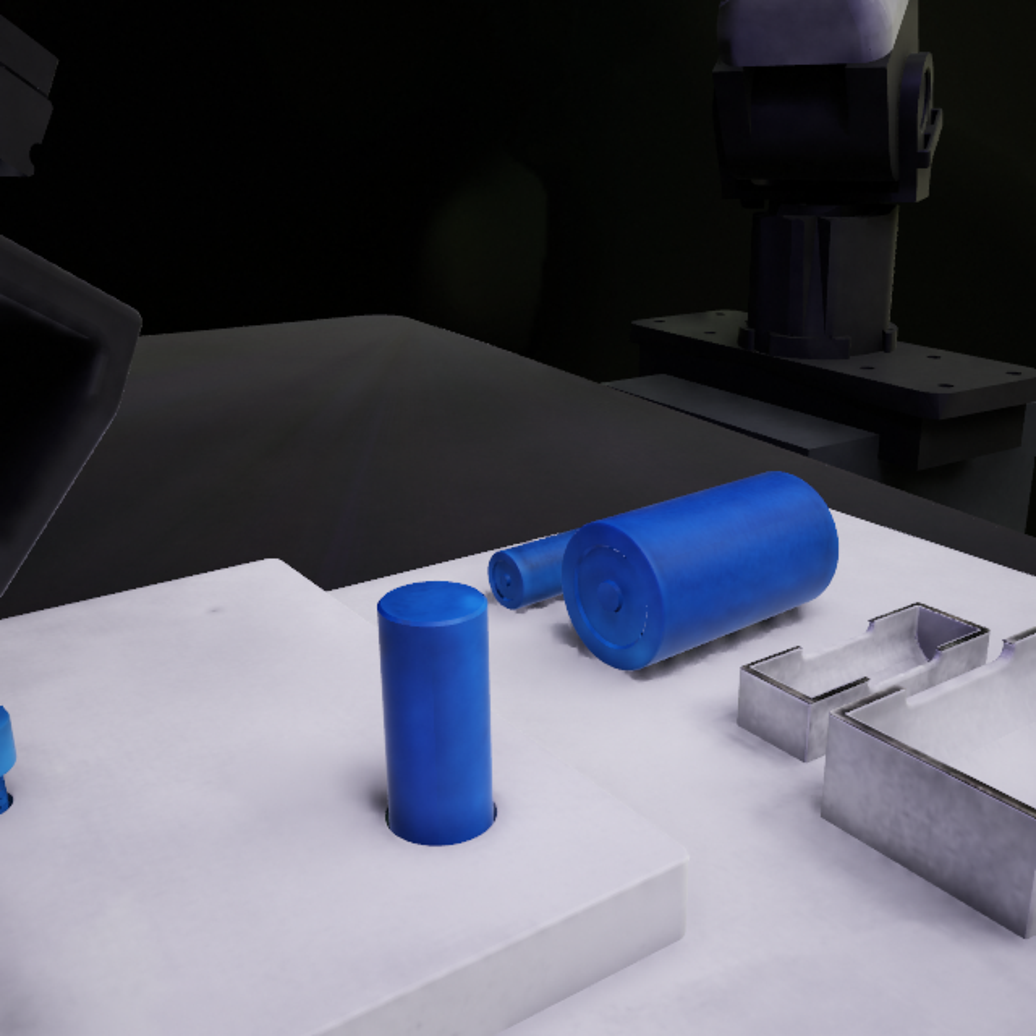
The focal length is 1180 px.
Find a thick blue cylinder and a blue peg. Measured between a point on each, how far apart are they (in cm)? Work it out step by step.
Thick blue cylinder: at (679, 575), depth ≈ 24.3 cm
Blue peg: at (416, 675), depth ≈ 16.5 cm
Gap in the image plane ≈ 4.8 cm
Depth gap = 24.3 - 16.5 = 7.8 cm
Straight-line distance = √(gap in the image plane² + depth gap²) = √(4.8² + 7.8²) = 9.2 cm
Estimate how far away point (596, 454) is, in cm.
44.2
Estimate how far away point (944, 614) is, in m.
0.251
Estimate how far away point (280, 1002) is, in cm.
14.2
